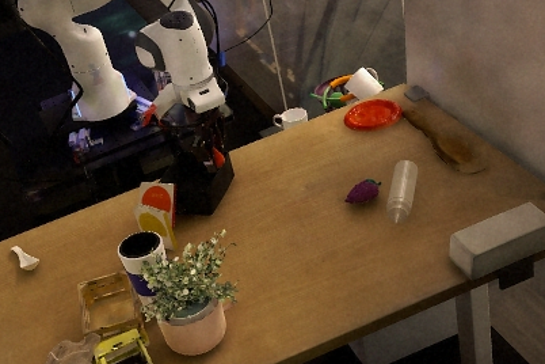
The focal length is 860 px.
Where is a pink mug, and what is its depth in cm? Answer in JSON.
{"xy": [189, 336], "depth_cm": 156.6}
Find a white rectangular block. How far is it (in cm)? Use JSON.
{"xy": [473, 257], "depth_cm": 156.3}
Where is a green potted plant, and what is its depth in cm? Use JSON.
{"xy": [185, 295], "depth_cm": 155.8}
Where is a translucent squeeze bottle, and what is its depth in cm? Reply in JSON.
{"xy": [404, 188], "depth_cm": 178.9}
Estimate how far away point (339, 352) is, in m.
2.533
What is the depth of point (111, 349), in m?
1.516
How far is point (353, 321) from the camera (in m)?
1.583
